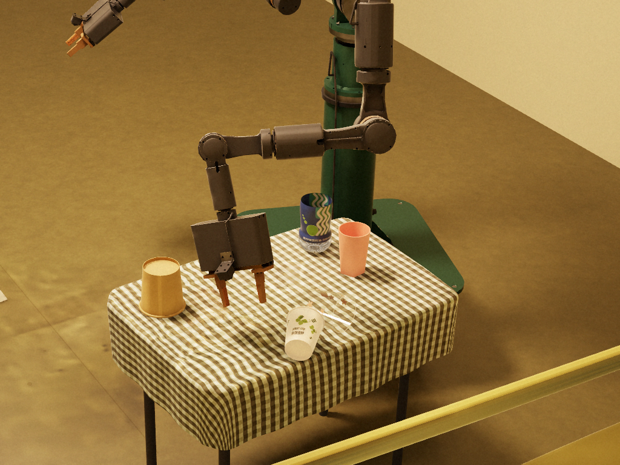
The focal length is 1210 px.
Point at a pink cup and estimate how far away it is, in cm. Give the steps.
Pixel: (349, 258)
Edge pixels: (354, 221), (354, 277)
Span in the image = 277 - 221 = 56 px
Real span ≈ 11.4 cm
Distance from the camera = focal length × real span / span in the image = 1210 × 11.4 / 56 = 246.3 cm
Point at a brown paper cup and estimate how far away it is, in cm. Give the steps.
Pixel: (157, 293)
Edge pixels: (162, 256), (162, 318)
Span in the image = 318 - 256 = 62 px
Real span ≈ 12.1 cm
Distance from the camera = focal length × real span / span in the image = 1210 × 12.1 / 62 = 236.1 cm
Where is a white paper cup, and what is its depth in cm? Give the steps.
Pixel: (304, 342)
Edge pixels: (289, 357), (311, 307)
Span in the image = √((311 - 289)² + (357 - 307)²) = 55 px
Real span ≈ 10.1 cm
Distance from the camera = focal length × real span / span in the image = 1210 × 10.1 / 55 = 222.2 cm
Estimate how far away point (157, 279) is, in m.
2.284
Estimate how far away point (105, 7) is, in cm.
298.0
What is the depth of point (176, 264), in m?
2.331
